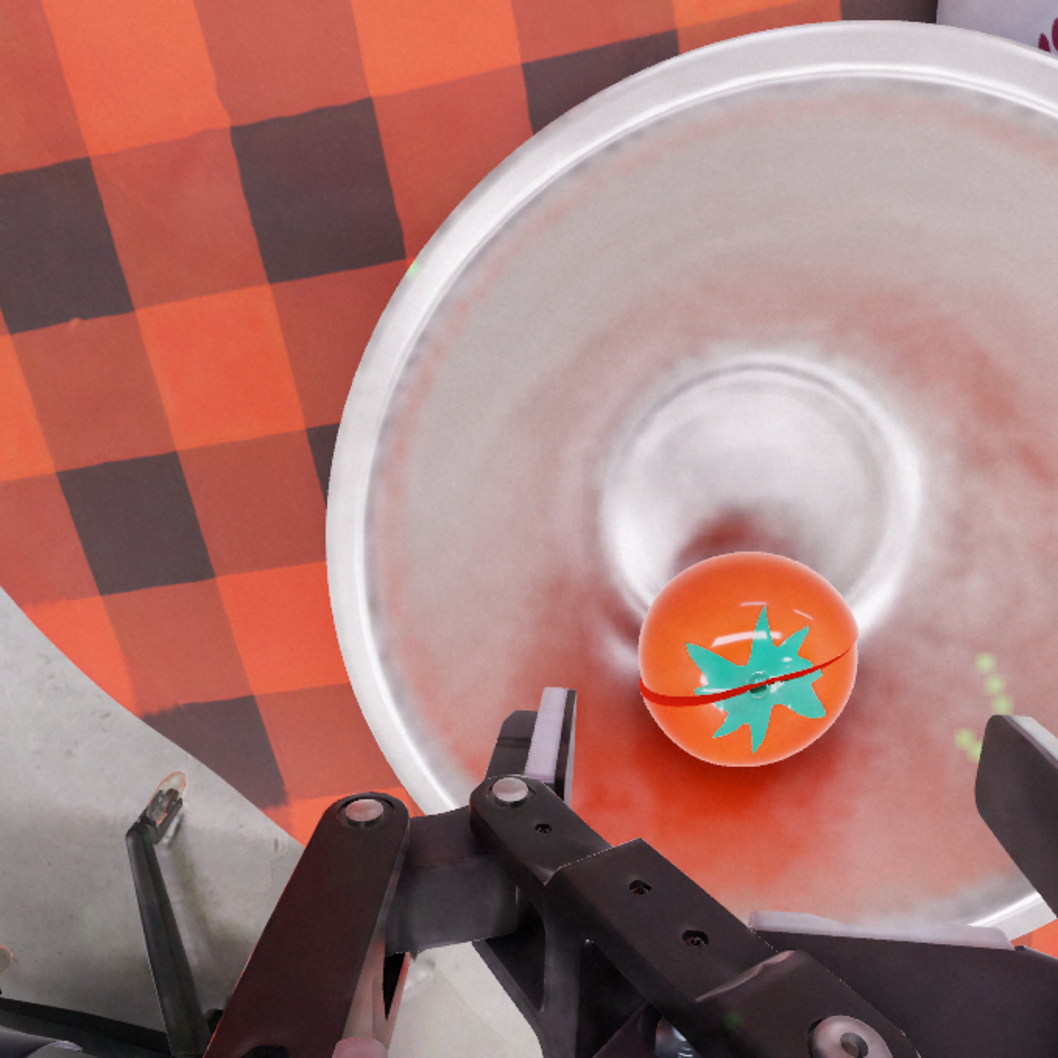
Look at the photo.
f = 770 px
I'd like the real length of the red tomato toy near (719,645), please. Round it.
I'd guess 5 cm.
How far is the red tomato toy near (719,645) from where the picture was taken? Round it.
Depth: 19 cm.
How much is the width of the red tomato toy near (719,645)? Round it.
Around 4 cm, I'd say.
